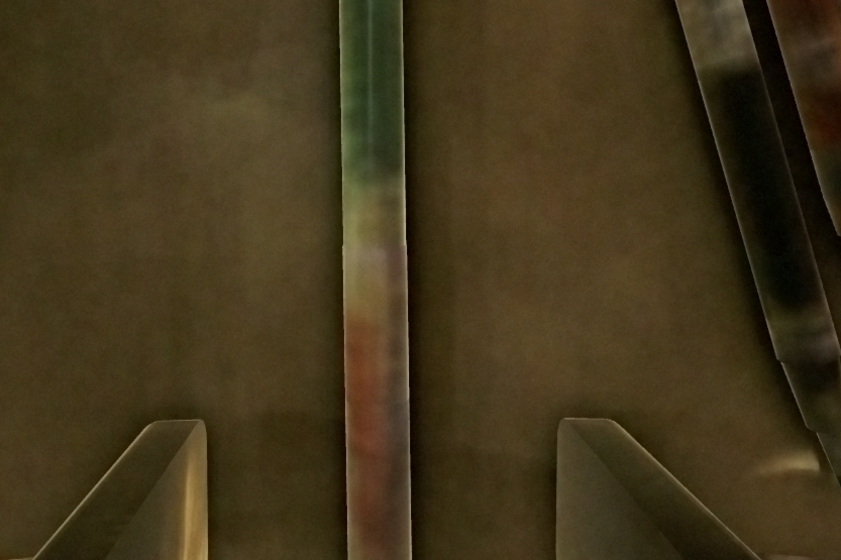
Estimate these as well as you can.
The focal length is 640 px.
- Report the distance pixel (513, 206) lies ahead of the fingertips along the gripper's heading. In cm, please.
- ~0.6 cm
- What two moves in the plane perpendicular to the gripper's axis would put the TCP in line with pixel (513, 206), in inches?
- 0.7 in right, then 1.4 in up
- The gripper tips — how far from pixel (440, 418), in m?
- ~0.012 m
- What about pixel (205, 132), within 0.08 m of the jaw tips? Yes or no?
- Yes
